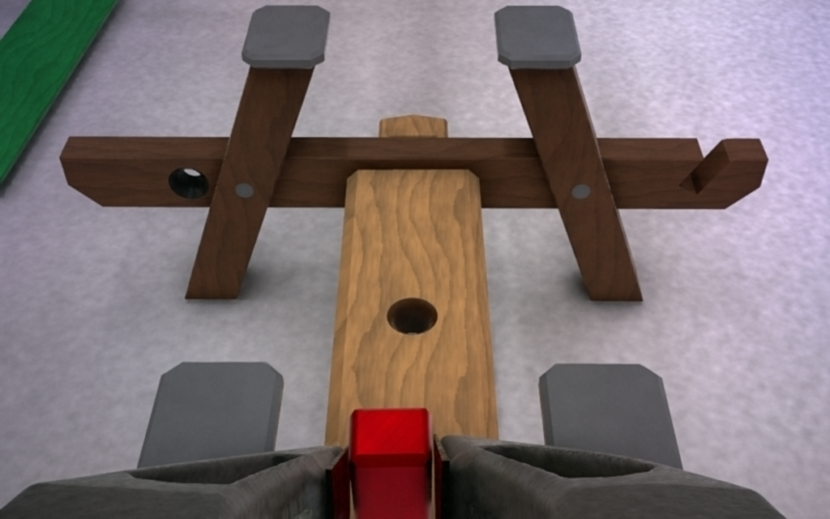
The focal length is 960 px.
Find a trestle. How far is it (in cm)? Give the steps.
Position in the image: (607, 167)
Edge pixels: (62, 150), (766, 154)
Apparent span = √((766 - 62)² + (154 - 150)²) = 704 px
Real span ≈ 19.1 cm
Distance from the camera = focal length · real span / apparent span = 960 · 19.1 / 704 = 26.0 cm
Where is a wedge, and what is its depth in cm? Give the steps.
Position in the image: (375, 436)
Edge pixels: (348, 463), (432, 463)
Apparent span = 432 - 348 = 84 px
Real span ≈ 1.2 cm
Distance from the camera = focal length · real span / apparent span = 960 · 1.2 / 84 = 13.7 cm
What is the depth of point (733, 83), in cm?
38.0
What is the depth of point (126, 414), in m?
0.261
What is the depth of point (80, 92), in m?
0.378
